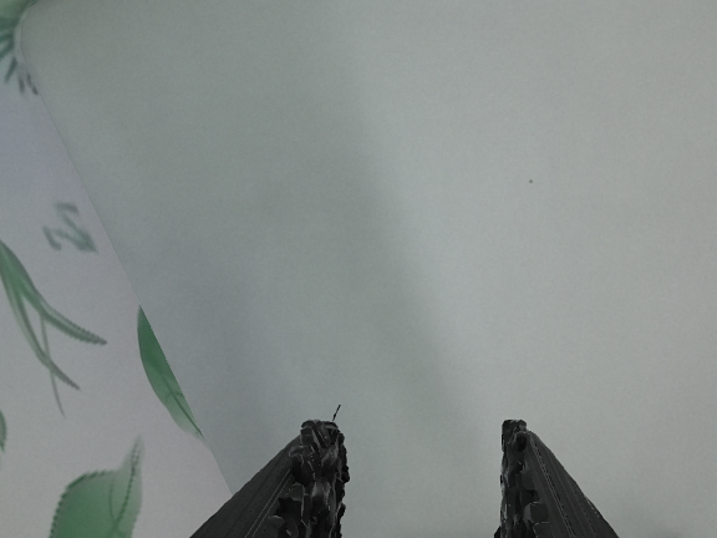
From this vantage point, how far off is point (682, 130), in cm?
34.3
Please report the up or down distance, in the wrist camera image, between the gripper's pointing line and point (169, 16). Use cm. Count up as positive.
2.0
how far ahead along the gripper direction is point (169, 16)
Use cm.
31.3
